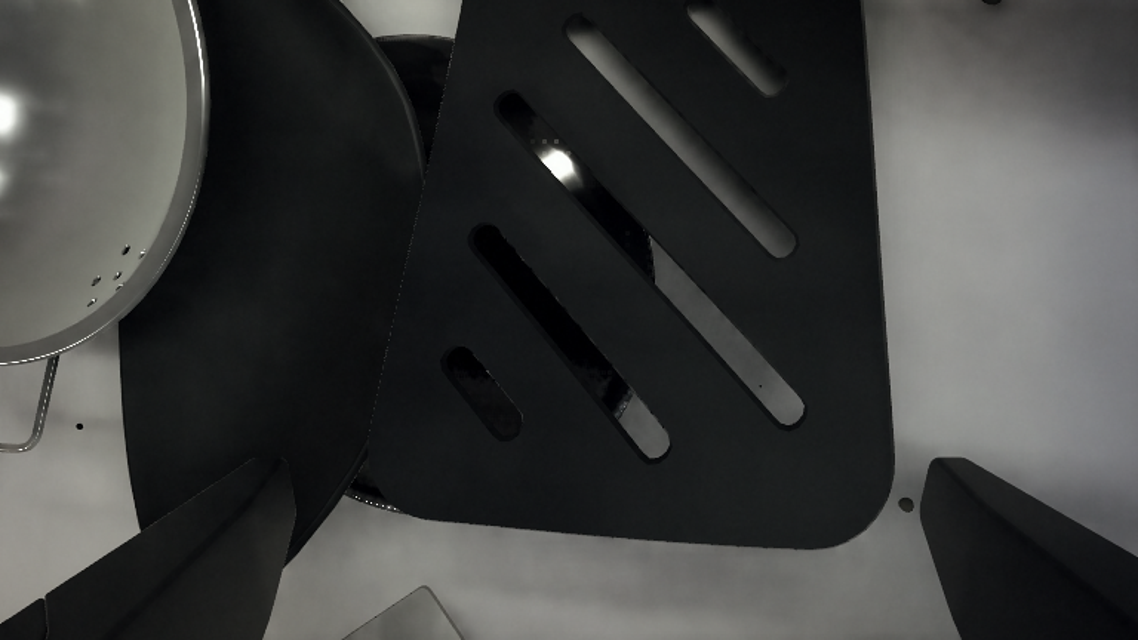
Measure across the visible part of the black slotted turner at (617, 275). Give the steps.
Real size ≈ 7.3 cm
Edges: (403, 275), (882, 275)
Apparent size = 882 − 403 = 479 px
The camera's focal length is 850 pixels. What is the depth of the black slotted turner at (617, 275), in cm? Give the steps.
Depth = focal length × real size / apparent size = 850 × 7.3 / 479 = 13.0 cm
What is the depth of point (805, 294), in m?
0.12
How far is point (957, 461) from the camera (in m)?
0.11
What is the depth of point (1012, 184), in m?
0.14
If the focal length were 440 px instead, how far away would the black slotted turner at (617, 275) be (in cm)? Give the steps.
Depth = focal length × real size / apparent size = 440 × 7.3 / 479 = 6.7 cm
